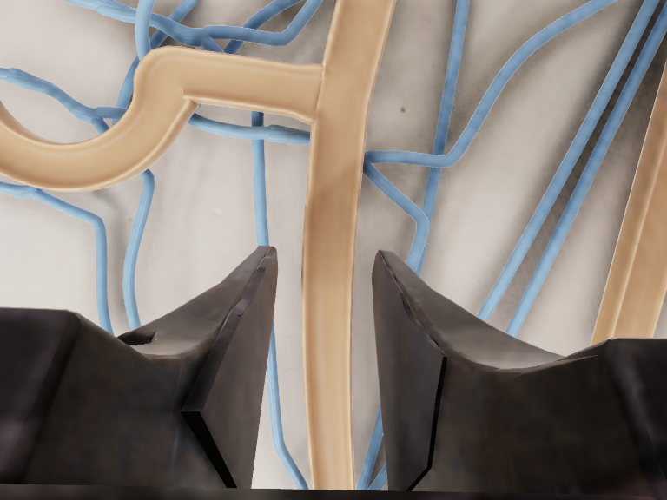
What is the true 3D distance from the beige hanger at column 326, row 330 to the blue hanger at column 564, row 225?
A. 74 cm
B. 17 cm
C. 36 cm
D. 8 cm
D. 8 cm
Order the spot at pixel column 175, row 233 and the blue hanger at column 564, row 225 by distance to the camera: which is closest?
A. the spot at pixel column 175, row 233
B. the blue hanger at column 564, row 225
B. the blue hanger at column 564, row 225
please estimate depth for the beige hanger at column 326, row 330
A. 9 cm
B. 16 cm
B. 16 cm
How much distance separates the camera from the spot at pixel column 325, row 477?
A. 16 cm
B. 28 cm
A. 16 cm
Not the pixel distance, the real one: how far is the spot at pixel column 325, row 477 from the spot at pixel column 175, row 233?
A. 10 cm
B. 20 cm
A. 10 cm
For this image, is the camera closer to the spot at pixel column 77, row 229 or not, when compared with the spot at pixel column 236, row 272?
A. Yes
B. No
B. No
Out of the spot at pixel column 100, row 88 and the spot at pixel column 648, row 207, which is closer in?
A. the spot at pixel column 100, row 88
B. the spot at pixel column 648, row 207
B. the spot at pixel column 648, row 207
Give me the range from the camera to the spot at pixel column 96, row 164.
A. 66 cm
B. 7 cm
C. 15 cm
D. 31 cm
C. 15 cm
